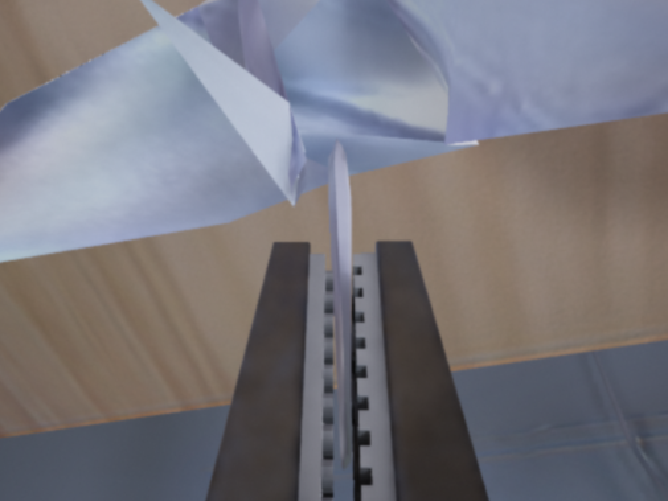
depth of the spot at 377,52
I need it in millimeters. Answer in JSON. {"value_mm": 120}
The spot at 228,33 is how far from the spot at 236,68? I need it in millimeters. Answer in JSON. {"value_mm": 44}
The spot at 660,157 — depth? I need it in millimeters. Answer in JSON. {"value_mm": 297}
